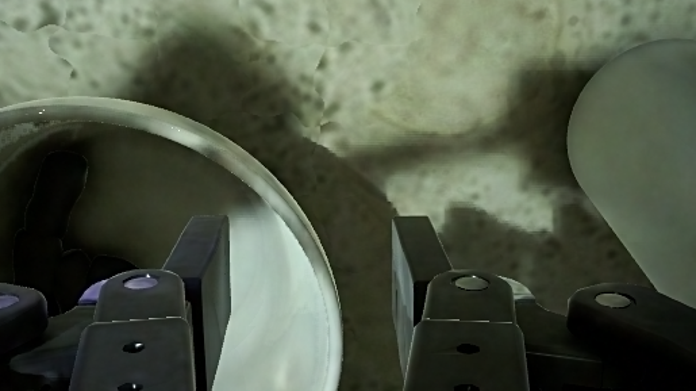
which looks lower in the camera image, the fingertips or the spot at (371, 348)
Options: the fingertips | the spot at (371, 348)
the spot at (371, 348)

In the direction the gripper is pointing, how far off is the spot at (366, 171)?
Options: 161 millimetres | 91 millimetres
161 millimetres

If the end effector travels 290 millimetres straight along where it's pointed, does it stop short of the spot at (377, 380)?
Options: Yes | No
No

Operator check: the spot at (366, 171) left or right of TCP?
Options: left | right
right

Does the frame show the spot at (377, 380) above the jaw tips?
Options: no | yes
no

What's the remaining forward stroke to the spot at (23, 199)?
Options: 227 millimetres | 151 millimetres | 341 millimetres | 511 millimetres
151 millimetres

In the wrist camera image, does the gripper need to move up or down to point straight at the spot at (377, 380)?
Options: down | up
down

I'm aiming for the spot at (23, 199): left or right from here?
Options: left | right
left

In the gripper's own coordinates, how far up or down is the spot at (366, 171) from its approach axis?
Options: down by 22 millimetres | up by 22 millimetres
down by 22 millimetres

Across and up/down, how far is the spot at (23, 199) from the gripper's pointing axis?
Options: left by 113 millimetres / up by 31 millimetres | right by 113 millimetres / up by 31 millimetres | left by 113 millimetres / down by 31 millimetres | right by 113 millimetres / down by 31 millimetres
left by 113 millimetres / down by 31 millimetres

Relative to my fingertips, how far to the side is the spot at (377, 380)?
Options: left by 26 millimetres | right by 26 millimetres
right by 26 millimetres

